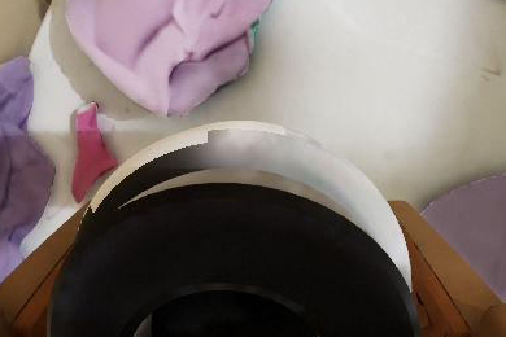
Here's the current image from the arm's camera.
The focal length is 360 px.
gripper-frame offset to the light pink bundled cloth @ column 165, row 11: left by 5cm; up by 5cm; forward by 12cm
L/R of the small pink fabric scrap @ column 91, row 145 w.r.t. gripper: left
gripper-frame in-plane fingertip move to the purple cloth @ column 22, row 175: left by 16cm; down by 4cm
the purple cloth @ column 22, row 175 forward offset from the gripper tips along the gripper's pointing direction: 14cm
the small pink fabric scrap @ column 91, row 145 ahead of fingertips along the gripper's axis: 14cm
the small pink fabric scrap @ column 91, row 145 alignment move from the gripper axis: left by 10cm; down by 2cm
